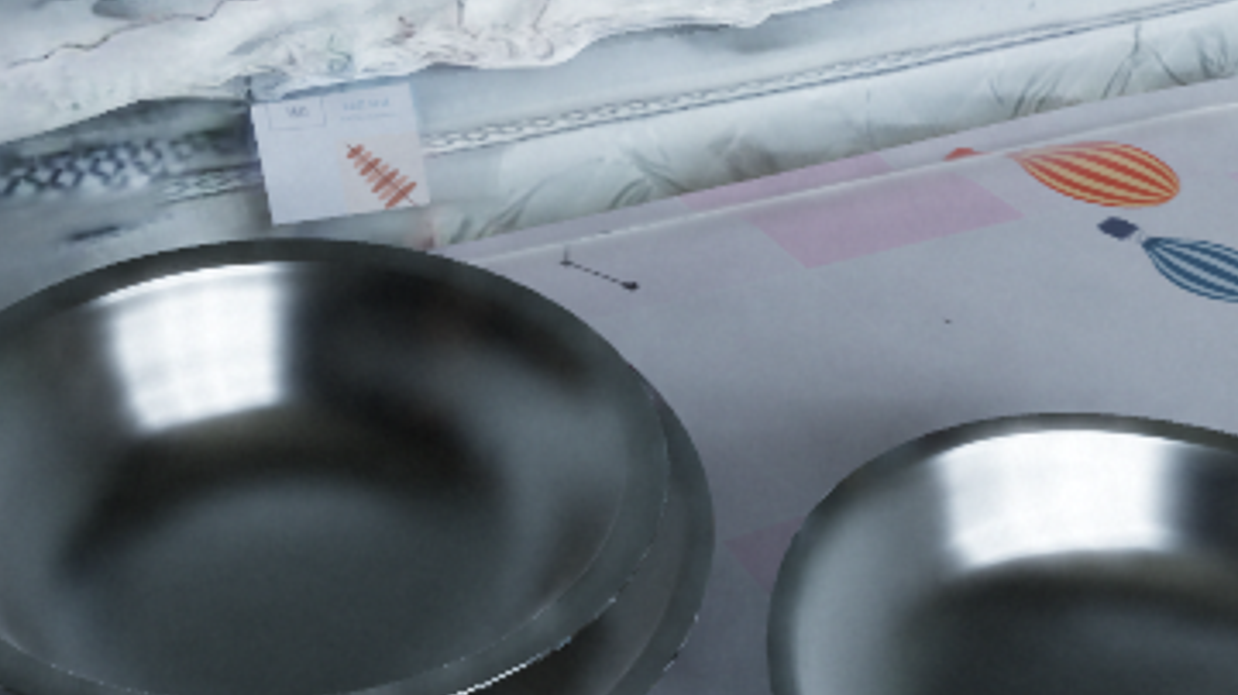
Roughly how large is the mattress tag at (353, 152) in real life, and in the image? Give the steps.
Actual size ≈ 5.2 cm
Opposite edges: (262, 166), (418, 143)
Size in pixels = √((418 - 262)² + (166 - 143)²) = 158 px
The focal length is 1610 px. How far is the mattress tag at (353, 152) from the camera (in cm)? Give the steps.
Distance from the camera = focal length × actual size / size in pixels = 1610 × 5.2 / 158 = 53.0 cm
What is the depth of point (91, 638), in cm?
33.5
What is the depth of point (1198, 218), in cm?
56.7
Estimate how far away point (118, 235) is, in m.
0.552
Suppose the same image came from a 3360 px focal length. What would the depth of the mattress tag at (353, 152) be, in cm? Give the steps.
Distance from the camera = focal length × actual size / size in pixels = 3360 × 5.2 / 158 = 110.6 cm
